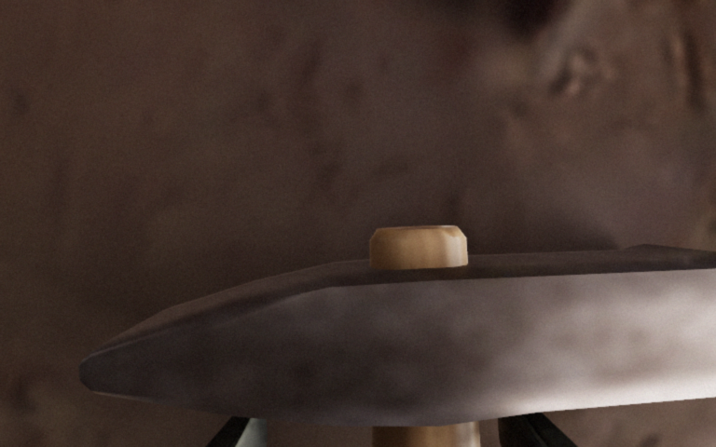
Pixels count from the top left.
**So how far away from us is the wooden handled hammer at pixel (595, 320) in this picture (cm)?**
About 6.9 centimetres from the camera.

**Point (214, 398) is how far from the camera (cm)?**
Estimated at 6.6 centimetres.

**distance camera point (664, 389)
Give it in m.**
Point (664, 389) sits about 0.071 metres away.

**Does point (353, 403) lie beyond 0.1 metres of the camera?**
no

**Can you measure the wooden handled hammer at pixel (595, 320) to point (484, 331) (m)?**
Estimated: 0.024 metres.

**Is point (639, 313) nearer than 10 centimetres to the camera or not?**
yes

